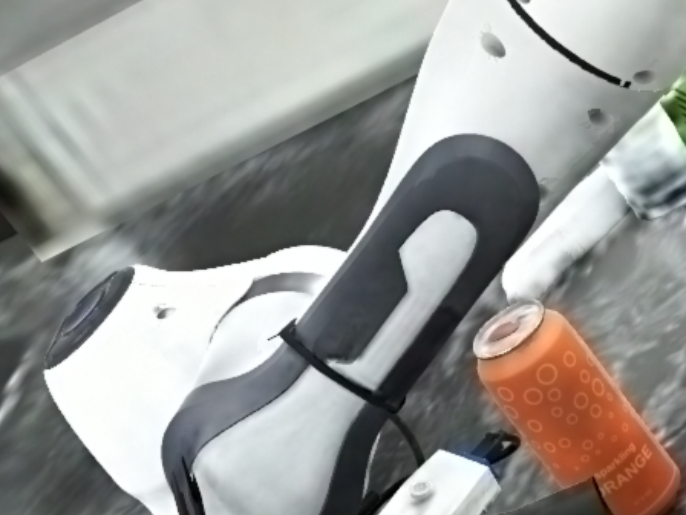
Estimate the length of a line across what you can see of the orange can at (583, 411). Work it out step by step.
Actual size ≈ 6.5 cm
Edge pixels: (534, 450), (616, 387)
Apparent size = √((616 − 534)² + (450 − 387)²) = 103 px
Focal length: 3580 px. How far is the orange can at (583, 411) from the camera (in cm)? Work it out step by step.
Distance = focal length × actual size ÷ apparent size = 3580 × 6.5 ÷ 103 = 225.9 cm
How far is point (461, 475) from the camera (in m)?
1.86
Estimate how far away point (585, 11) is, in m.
1.62
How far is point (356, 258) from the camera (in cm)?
166.9
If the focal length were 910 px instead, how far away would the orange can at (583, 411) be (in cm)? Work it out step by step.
Distance = focal length × actual size ÷ apparent size = 910 × 6.5 ÷ 103 = 57.4 cm
